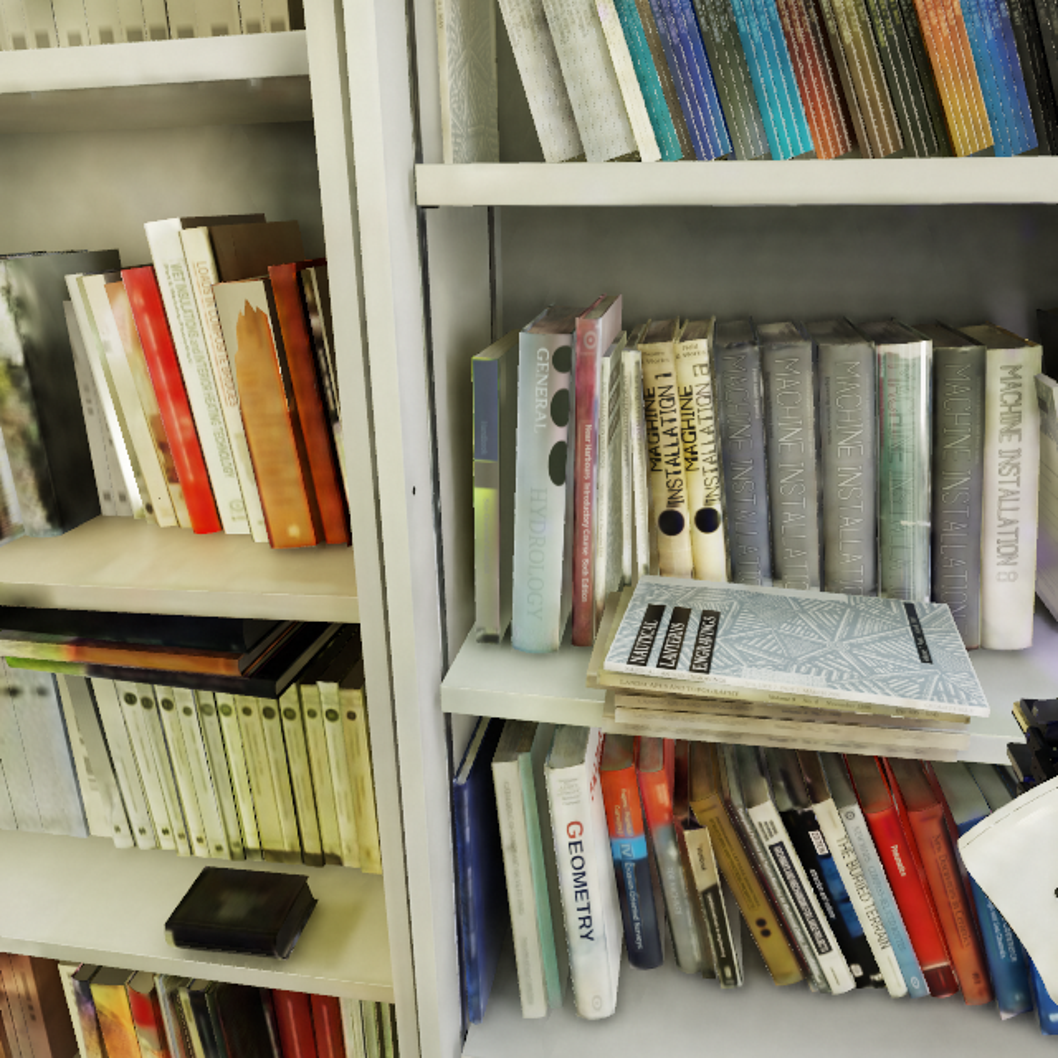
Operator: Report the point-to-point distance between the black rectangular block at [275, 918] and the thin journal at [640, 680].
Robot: About 49.3 centimetres
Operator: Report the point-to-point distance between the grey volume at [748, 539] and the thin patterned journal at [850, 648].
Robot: About 15.2 centimetres
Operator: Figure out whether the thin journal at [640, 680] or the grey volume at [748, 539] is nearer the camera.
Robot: The thin journal
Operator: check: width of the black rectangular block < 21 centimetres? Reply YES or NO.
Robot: YES
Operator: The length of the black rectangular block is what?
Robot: About 12.9 centimetres
